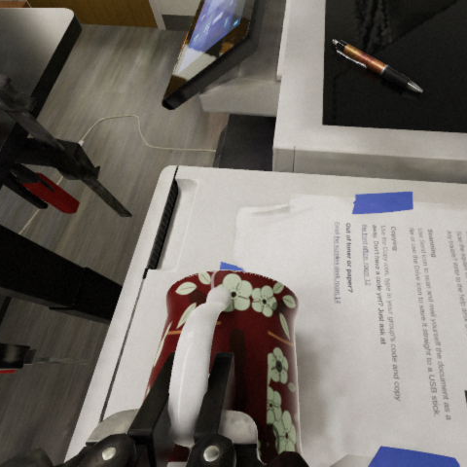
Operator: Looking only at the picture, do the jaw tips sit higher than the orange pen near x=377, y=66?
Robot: No.
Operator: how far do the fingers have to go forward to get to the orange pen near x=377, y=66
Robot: 28.5 cm.
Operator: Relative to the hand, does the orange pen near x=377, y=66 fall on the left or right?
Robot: Right.
